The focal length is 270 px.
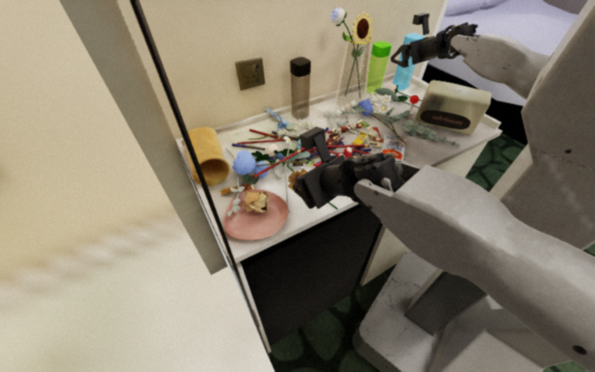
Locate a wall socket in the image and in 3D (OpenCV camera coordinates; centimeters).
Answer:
[249, 74], at (-15.2, -35.0, 84.5)

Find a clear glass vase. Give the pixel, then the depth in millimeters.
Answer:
(347, 87), 953 millimeters

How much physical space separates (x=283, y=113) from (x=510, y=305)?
857 millimetres

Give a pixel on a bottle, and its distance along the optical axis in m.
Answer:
(300,83), 0.868 m

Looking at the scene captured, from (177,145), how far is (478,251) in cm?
84.5

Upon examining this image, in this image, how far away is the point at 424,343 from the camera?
105.0cm

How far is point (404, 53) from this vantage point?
2.769 ft

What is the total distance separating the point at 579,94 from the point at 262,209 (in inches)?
23.36

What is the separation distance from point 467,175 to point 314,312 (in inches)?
61.71

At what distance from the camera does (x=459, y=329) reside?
96.6 cm

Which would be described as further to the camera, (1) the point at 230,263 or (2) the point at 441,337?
(2) the point at 441,337

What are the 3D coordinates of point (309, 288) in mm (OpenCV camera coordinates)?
(45, 383, 1003)

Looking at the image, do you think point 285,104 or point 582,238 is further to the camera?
point 285,104

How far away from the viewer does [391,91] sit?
102.6 centimetres

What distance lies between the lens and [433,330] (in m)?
1.04

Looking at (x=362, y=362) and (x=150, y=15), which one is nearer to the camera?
(x=150, y=15)

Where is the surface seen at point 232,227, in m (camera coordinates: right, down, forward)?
(-0.158, 0.100, 0.650)

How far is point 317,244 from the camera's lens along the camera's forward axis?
779 millimetres

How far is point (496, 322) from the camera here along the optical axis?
0.86 m

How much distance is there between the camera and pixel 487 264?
30.1 cm
